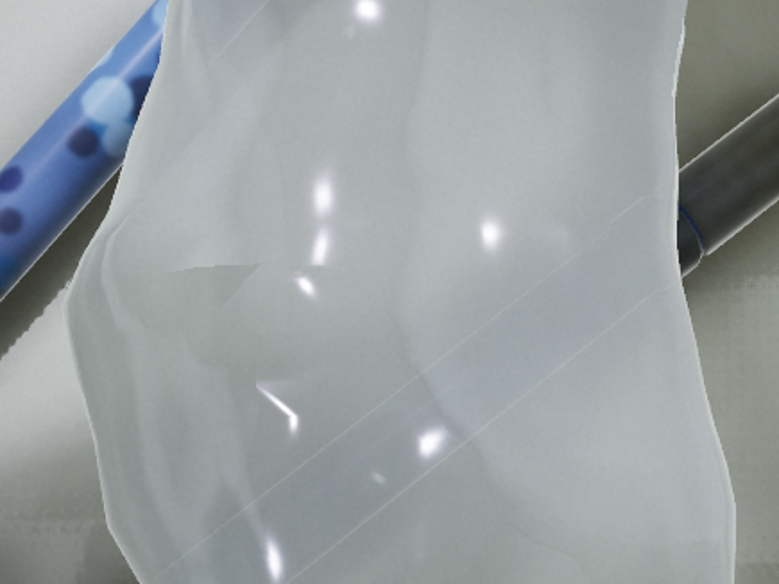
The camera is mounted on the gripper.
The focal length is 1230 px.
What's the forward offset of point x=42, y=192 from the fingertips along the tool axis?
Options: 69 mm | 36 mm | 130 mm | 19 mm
36 mm
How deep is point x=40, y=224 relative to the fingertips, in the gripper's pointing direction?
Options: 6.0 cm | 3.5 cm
3.5 cm
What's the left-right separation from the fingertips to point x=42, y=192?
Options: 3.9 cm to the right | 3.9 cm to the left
3.9 cm to the left
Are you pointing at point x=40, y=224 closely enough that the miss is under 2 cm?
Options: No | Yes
No
